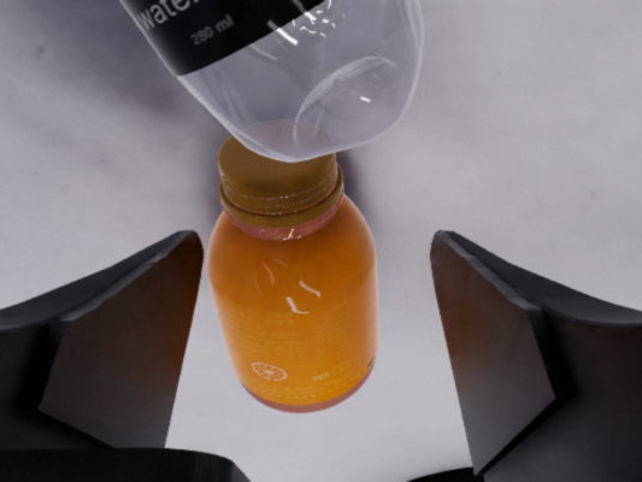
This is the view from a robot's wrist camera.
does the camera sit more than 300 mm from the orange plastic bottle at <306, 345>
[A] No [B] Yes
A
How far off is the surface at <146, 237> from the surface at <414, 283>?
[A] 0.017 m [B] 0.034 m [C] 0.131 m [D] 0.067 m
C
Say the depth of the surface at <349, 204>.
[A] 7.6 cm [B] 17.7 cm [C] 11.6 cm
B
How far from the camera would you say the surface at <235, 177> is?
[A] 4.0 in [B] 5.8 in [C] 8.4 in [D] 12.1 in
B
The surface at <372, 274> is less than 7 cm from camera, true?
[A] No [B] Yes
A
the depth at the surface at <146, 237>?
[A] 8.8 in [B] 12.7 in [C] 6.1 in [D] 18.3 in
A
